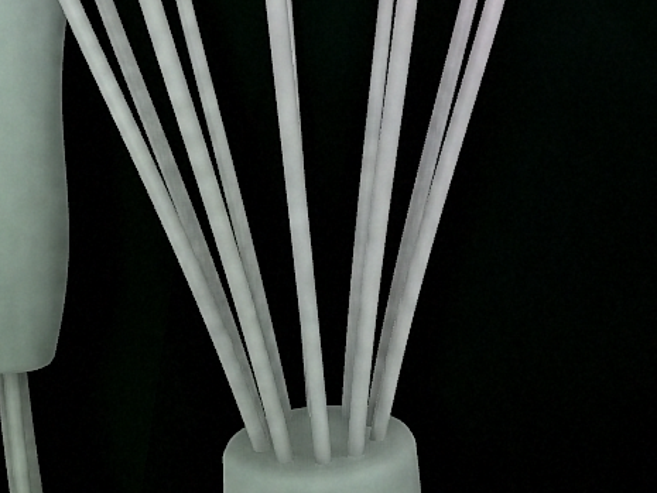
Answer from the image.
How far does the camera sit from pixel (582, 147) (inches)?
4.5 in.
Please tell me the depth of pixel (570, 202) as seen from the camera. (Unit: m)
0.115 m.
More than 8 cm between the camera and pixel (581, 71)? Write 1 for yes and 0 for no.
1
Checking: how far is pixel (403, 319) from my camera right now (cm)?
10.0 cm.
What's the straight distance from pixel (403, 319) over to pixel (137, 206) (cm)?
4.3 cm.
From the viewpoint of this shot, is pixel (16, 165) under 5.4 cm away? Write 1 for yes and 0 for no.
0
